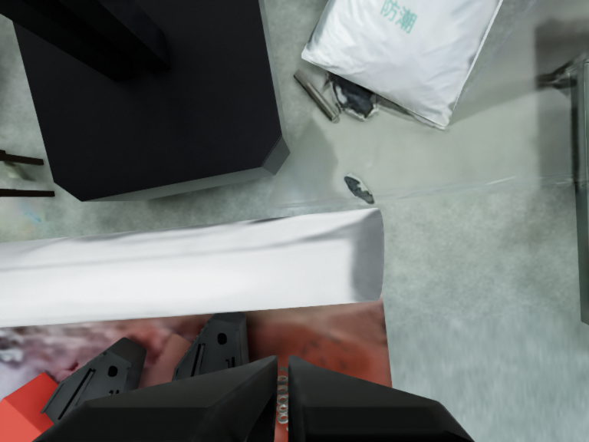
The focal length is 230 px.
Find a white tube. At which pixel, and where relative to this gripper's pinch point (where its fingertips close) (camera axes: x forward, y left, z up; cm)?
[93, 290], offset (0.5, 8.1, 3.2)

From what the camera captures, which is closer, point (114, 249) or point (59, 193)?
point (114, 249)

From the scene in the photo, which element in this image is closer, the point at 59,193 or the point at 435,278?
the point at 435,278

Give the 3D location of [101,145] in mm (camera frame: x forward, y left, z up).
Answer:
(584, 483, 189)

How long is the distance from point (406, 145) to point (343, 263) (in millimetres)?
807

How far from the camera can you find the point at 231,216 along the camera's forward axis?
2.745 feet

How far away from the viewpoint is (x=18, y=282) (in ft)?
0.337

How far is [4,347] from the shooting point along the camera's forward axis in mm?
124

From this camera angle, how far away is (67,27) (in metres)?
0.408

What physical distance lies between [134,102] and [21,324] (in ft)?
2.054

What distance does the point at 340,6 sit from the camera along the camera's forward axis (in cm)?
57.5

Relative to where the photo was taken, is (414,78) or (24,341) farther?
(414,78)

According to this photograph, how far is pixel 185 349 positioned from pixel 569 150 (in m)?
1.141

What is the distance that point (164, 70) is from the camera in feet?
1.821

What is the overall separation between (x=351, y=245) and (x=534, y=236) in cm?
102.1

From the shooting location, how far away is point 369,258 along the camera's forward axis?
0.294 ft

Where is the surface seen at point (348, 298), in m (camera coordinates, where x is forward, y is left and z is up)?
(0.094, -0.022, -0.031)

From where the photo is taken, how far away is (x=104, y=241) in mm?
104
